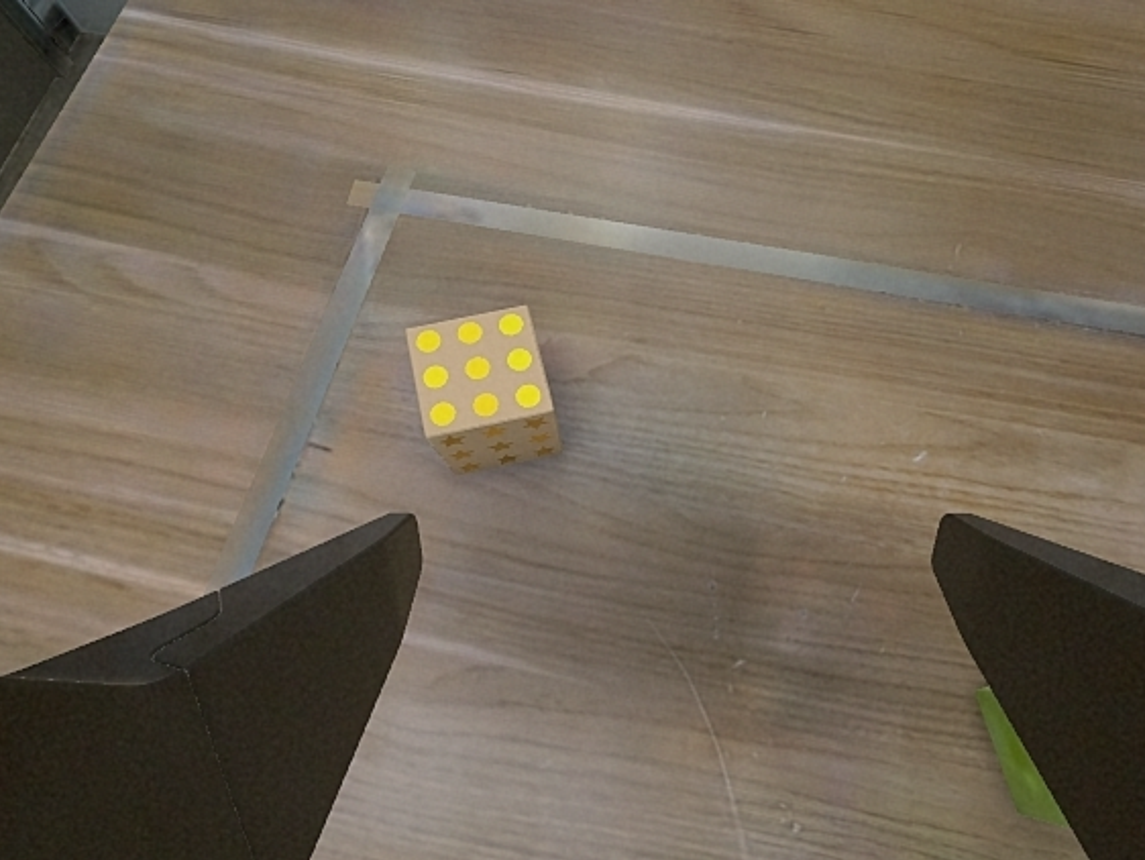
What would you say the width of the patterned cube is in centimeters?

5.6 centimeters

